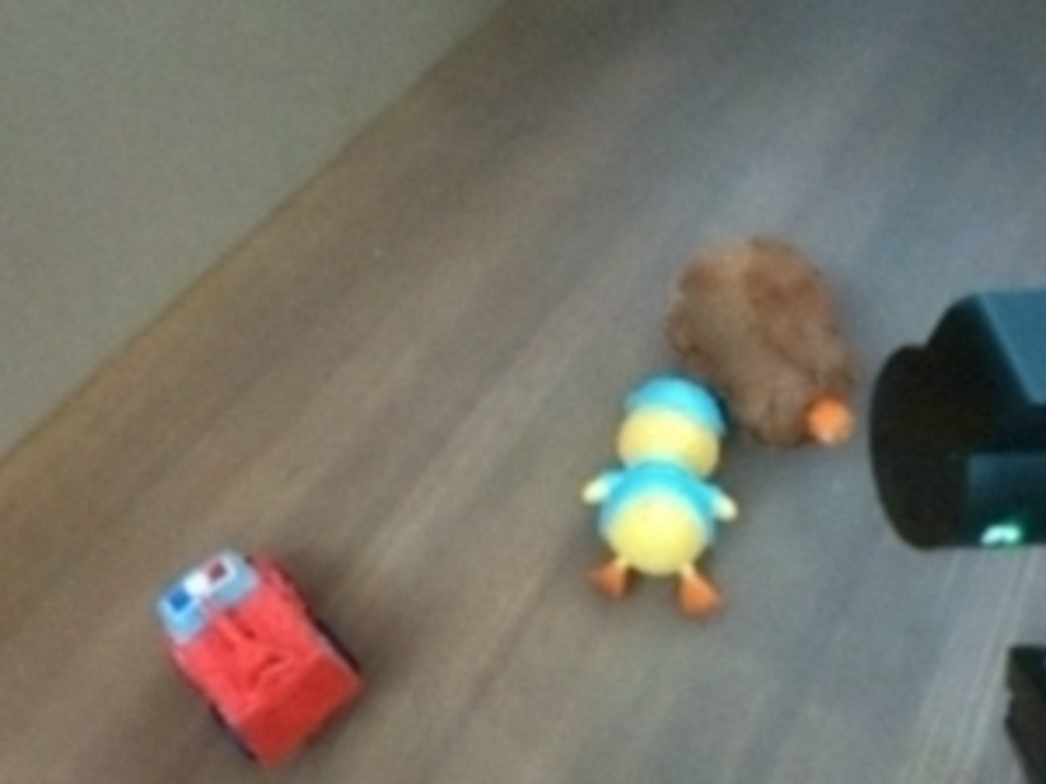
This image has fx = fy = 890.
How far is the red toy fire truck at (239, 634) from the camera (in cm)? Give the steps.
Physical span ≈ 8.8 cm
Edges: (189, 574), (317, 727)
Span in the image = √((317 − 189)² + (727 − 574)²) = 199 px
Depth = focal length × physical span / span in the image = 890 × 8.8 / 199 = 39.4 cm
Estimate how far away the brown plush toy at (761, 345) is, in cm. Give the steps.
Physical span ≈ 11.9 cm
Edges: (720, 243), (802, 447)
Span in the image = √((802 − 720)² + (447 − 243)²) = 220 px
Depth = focal length × physical span / span in the image = 890 × 11.9 / 220 = 48.1 cm
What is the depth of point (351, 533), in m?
0.480
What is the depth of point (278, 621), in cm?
38.0
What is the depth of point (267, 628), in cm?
37.8
